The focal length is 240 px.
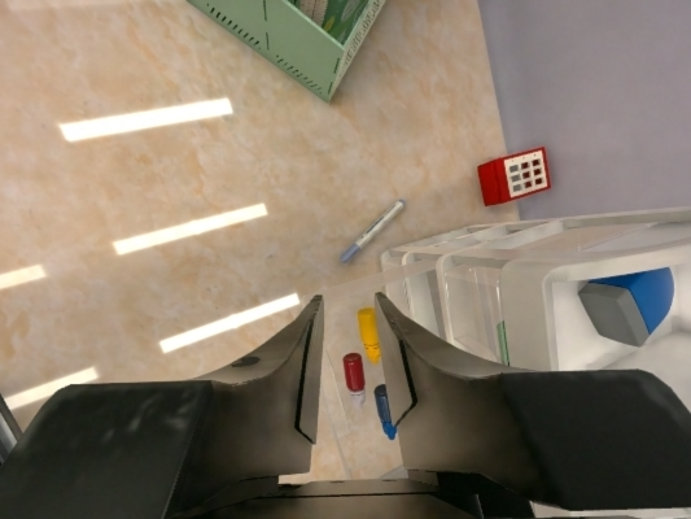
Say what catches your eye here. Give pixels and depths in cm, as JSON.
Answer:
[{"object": "red box", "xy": [501, 183], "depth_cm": 34.7}, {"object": "green file holder", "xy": [293, 40], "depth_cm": 24.4}, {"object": "white marker", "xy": [368, 236], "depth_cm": 32.5}]

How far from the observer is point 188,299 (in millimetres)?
288

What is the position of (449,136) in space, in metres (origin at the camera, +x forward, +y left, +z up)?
(0.359, -0.156, 0.185)

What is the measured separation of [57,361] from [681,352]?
0.562 meters

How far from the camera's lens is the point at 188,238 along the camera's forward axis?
0.284 meters

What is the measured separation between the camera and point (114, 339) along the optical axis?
0.273 meters

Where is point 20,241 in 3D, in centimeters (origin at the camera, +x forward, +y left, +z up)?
(24.7, 33.1, 1.8)

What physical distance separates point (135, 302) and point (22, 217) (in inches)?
5.16

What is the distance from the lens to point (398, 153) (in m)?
0.341

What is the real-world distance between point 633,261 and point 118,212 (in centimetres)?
41.9

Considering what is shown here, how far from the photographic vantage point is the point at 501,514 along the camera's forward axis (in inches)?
2.22

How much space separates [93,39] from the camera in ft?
0.819

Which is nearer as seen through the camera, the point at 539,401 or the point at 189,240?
the point at 539,401

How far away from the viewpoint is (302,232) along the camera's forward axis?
1.036 ft

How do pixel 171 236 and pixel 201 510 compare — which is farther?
pixel 171 236

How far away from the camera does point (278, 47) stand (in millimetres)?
262

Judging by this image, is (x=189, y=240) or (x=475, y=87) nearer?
(x=189, y=240)

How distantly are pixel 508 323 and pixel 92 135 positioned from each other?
16.57 inches
